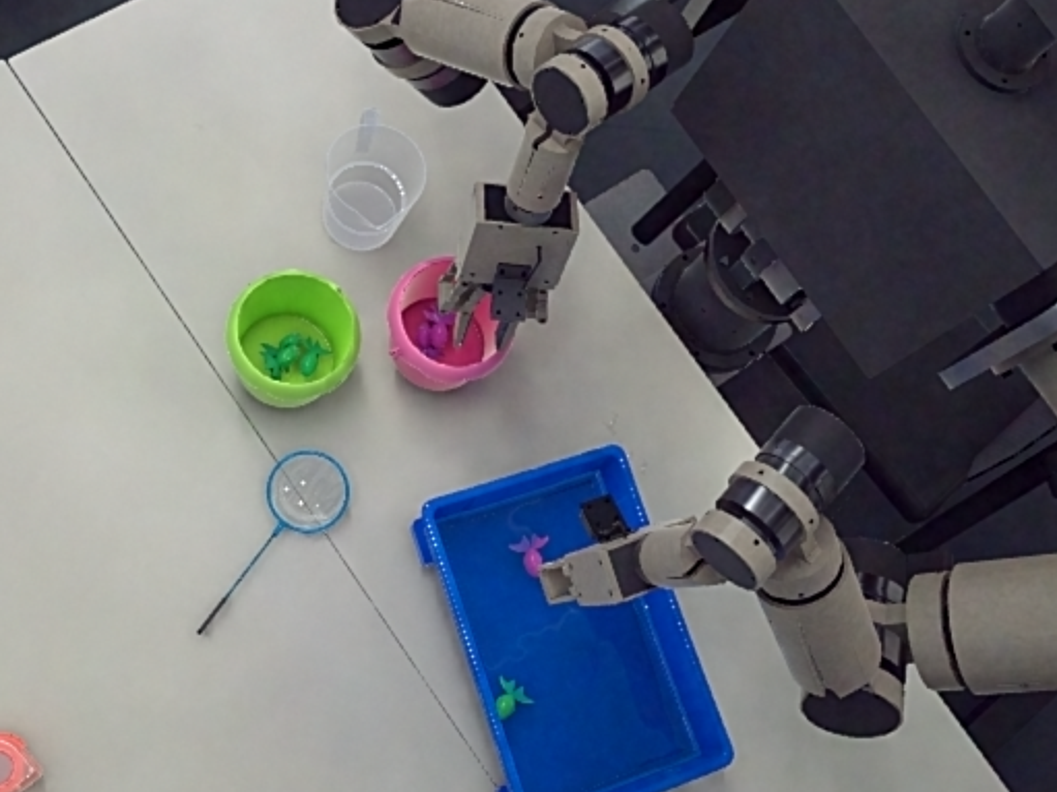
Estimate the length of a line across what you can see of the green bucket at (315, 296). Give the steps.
Actual span ≈ 11.7 cm
Edges: (233, 365), (353, 305)
Span in the image = sqrt((353 - 233)^2 + (365 - 305)^2) = 134 px
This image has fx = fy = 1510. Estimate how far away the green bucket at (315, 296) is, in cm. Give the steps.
Distance = focal length * actual span / span in the image = 1510 * 11.7 / 134 = 131.8 cm
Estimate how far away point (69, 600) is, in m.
1.300
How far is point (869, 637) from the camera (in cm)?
107.1
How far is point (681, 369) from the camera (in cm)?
150.8
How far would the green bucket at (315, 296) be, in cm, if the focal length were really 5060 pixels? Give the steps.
Distance = focal length * actual span / span in the image = 5060 * 11.7 / 134 = 441.8 cm
